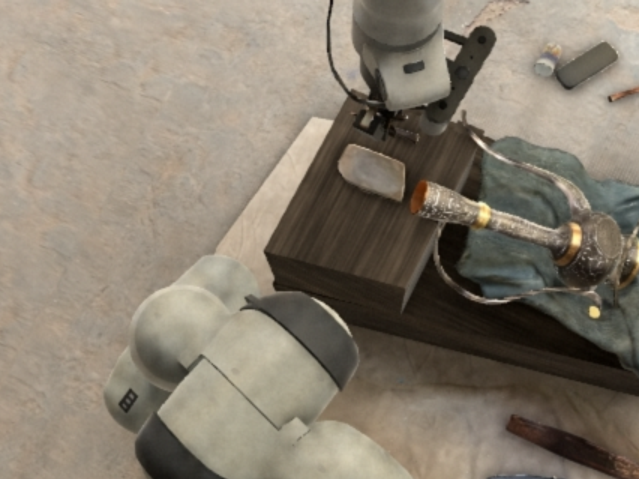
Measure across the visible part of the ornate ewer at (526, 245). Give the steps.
Actual span ≈ 26.4 cm
Edges: (435, 183), (596, 292)
Span in pixels = sqrt((596 - 435)^2 + (292 - 183)^2) = 194 px
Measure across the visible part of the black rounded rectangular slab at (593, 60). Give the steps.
Actual span ≈ 11.7 cm
Edges: (559, 82), (614, 48)
Span in pixels = sqrt((614 - 559)^2 + (82 - 48)^2) = 65 px
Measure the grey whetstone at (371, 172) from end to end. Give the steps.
Actual span ≈ 9.6 cm
Edges: (339, 160), (404, 185)
Span in pixels = sqrt((404 - 339)^2 + (185 - 160)^2) = 70 px
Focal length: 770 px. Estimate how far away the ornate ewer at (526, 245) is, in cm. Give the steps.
Distance from the camera = focal length * actual span / span in pixels = 770 * 26.4 / 194 = 104.8 cm
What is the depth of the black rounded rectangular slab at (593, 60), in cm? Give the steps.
Distance from the camera = focal length * actual span / span in pixels = 770 * 11.7 / 65 = 138.6 cm
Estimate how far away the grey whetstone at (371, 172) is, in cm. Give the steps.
Distance from the camera = focal length * actual span / span in pixels = 770 * 9.6 / 70 = 105.6 cm
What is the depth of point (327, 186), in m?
1.069
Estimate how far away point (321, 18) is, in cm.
149.9
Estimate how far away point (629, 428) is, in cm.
125.3
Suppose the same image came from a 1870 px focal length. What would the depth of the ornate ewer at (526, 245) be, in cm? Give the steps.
Distance from the camera = focal length * actual span / span in pixels = 1870 * 26.4 / 194 = 254.5 cm
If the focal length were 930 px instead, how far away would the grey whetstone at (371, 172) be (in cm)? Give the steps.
Distance from the camera = focal length * actual span / span in pixels = 930 * 9.6 / 70 = 127.5 cm
